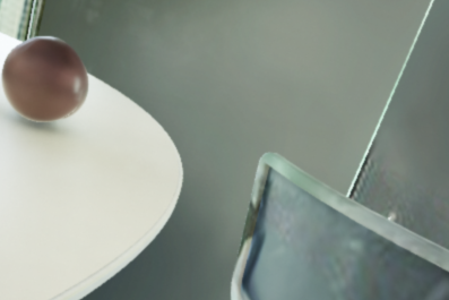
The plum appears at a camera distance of 0.321 m.
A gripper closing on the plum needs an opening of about 0.053 m.
